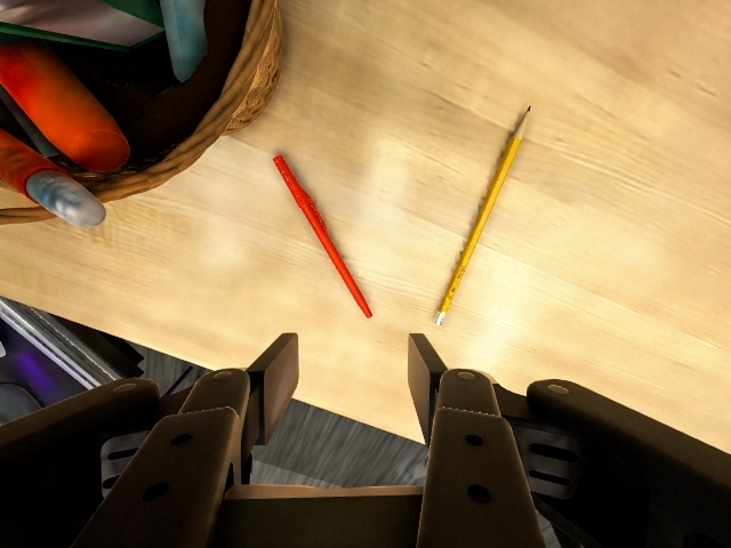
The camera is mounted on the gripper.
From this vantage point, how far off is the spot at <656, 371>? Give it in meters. It's about 0.27m away.
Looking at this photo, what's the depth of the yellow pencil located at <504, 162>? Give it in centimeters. The yellow pencil located at <504, 162> sits about 20cm away.
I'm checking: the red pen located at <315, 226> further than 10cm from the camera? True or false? true
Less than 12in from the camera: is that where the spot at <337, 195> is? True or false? true
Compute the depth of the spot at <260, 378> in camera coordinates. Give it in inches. Around 3in.
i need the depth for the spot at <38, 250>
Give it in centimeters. Depth: 26cm.
